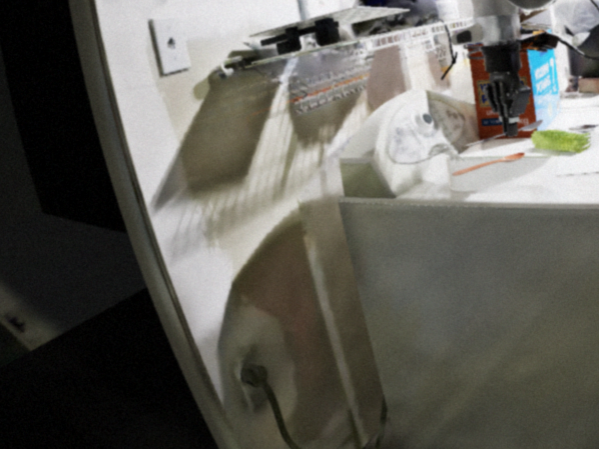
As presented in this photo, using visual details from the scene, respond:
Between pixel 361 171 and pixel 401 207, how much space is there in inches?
4.24

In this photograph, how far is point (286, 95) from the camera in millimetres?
1156

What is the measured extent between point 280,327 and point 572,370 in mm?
669

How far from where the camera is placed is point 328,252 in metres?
1.307

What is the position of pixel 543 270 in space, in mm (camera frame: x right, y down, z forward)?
(406, 89, 761)

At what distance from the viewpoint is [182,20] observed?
917mm

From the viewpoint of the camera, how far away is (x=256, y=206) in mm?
1112

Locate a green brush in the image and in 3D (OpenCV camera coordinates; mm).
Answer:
[568,139], at (548, -162, 890)

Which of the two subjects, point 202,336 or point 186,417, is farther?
point 186,417

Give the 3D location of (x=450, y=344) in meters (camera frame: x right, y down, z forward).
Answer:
(0.302, 0.256, 0.970)

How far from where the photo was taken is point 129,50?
84.1 centimetres

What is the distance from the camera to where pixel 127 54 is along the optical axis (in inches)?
33.02

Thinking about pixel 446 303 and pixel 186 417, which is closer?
pixel 446 303

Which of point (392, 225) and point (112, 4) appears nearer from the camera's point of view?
point (112, 4)

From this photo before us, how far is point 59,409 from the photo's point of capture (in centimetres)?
178.6

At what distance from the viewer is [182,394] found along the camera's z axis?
1.776 metres

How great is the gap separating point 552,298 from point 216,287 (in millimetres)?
663

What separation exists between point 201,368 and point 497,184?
2.312 ft
